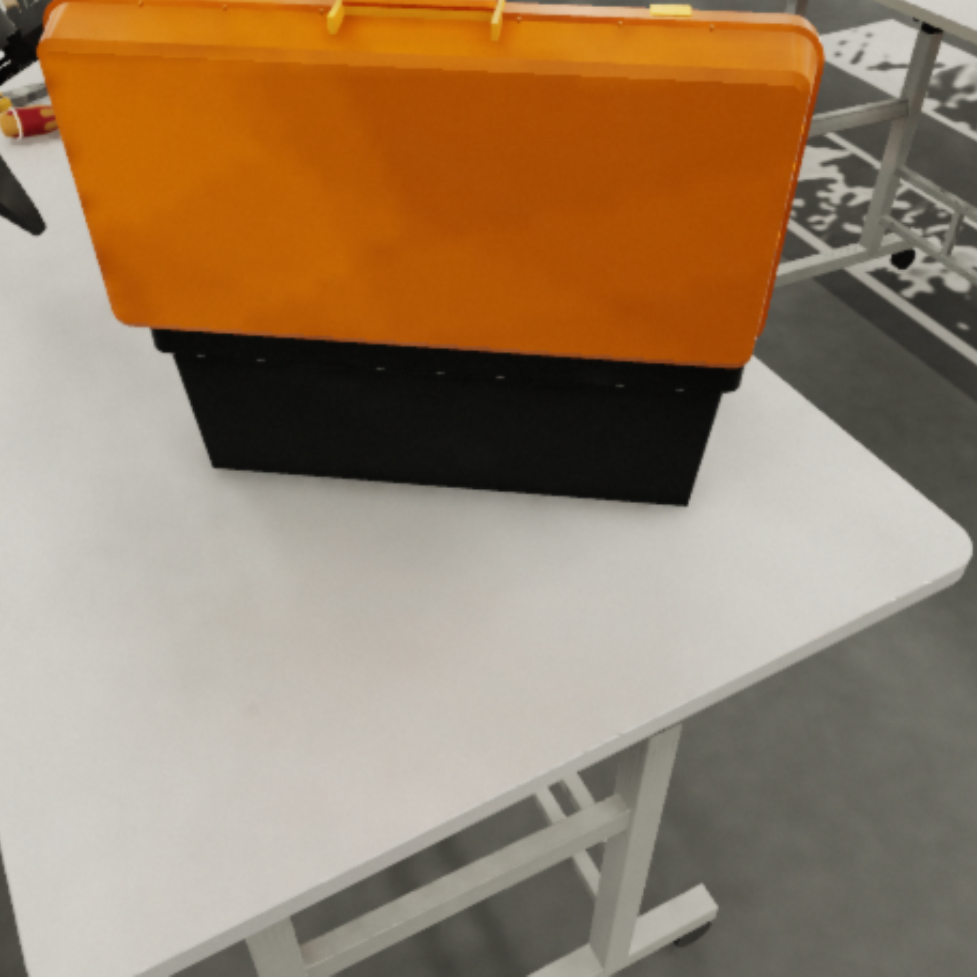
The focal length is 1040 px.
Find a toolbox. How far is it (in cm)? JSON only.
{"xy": [512, 278], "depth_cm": 52.5}
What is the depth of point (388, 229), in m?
0.514
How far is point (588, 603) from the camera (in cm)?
64.2
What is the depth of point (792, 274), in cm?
213.6
